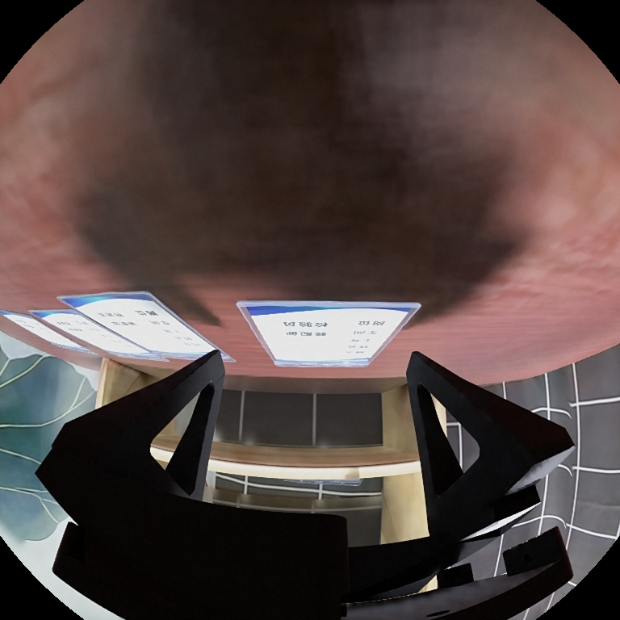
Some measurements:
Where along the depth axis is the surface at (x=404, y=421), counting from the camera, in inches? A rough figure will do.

It's roughly 12 in from the lens.

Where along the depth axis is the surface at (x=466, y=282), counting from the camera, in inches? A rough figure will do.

It's roughly 3 in from the lens.

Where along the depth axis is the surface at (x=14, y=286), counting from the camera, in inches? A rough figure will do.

It's roughly 3 in from the lens.

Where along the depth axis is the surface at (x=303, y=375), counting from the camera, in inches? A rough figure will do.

It's roughly 10 in from the lens.

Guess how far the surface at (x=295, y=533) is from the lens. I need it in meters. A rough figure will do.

The depth is 0.03 m.

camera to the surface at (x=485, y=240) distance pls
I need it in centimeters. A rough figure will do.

Close to 6 cm.

